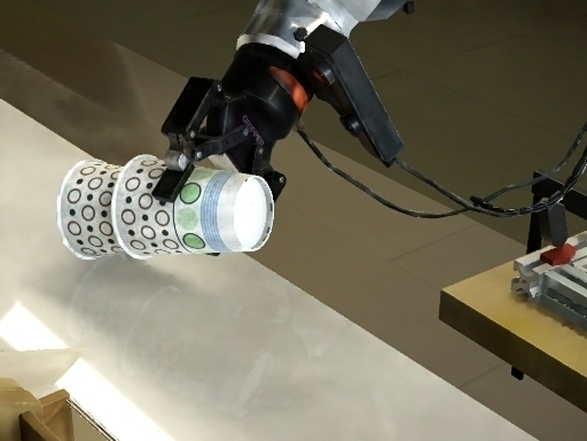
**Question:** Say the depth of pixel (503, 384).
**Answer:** 2.339 m.

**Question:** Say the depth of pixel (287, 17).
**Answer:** 0.987 m.

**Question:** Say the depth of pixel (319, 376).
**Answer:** 0.877 m.

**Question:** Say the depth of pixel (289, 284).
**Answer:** 0.996 m.

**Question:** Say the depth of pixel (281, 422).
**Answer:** 0.826 m.

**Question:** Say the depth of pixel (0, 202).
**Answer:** 1.122 m.

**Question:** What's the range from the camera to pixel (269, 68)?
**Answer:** 0.971 m.

